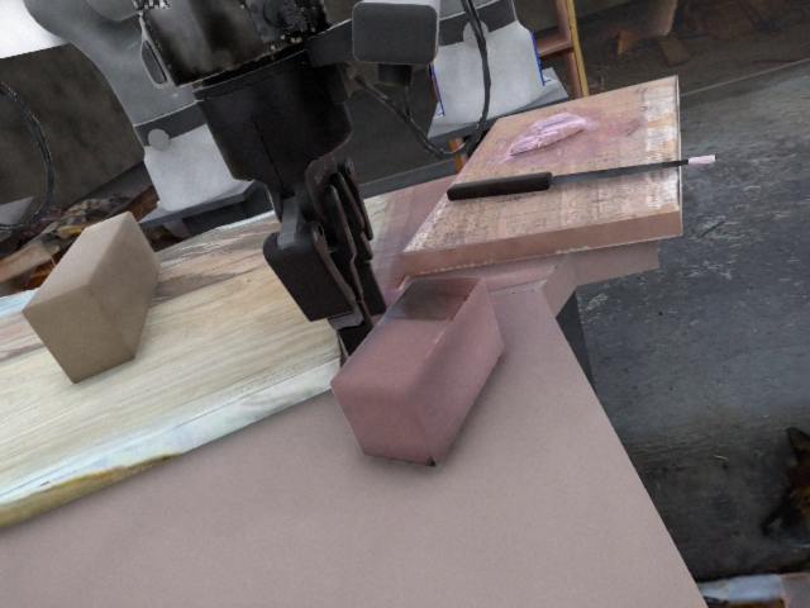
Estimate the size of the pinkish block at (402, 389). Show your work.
True size ≈ 10.8 cm
Endpoints: (366, 455), (466, 276)
Size in pixels = √((466 − 366)² + (455 − 276)²) = 205 px
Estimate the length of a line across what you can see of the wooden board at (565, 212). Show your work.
True size ≈ 20.1 cm
Endpoints: (413, 235), (682, 196)
Size in pixels = √((682 − 413)² + (235 − 196)²) = 272 px
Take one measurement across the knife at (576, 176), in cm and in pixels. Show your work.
True size ≈ 21.0 cm
Endpoints: (446, 194), (714, 158)
Size in pixels = √((714 − 446)² + (194 − 158)²) = 270 px
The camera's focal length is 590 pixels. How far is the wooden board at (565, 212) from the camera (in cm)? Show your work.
Depth = focal length × true size / size in pixels = 590 × 20.1 / 272 = 43.6 cm
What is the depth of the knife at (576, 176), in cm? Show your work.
Depth = focal length × true size / size in pixels = 590 × 21.0 / 270 = 45.9 cm
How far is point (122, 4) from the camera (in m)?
0.833
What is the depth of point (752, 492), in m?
1.136
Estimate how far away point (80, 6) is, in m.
0.837
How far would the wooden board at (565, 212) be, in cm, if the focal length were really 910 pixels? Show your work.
Depth = focal length × true size / size in pixels = 910 × 20.1 / 272 = 67.2 cm
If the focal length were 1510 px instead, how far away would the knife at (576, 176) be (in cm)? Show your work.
Depth = focal length × true size / size in pixels = 1510 × 21.0 / 270 = 117.4 cm
